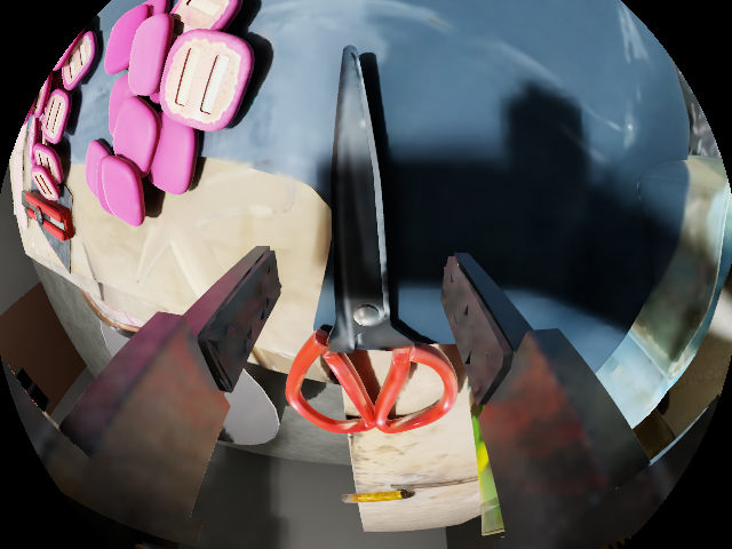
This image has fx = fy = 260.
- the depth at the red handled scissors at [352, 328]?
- It's about 4.2 inches away.
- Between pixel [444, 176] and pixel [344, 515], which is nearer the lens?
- Pixel [444, 176], I think.
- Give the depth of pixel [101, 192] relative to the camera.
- Approximately 3.7 inches.
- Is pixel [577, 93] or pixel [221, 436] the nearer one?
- Pretty sure it's pixel [577, 93].
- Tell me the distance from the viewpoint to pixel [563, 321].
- Estimated at 3.8 inches.
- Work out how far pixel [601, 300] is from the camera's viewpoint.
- It's 3.2 inches away.
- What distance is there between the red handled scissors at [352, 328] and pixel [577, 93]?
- My estimate is 5.8 inches.
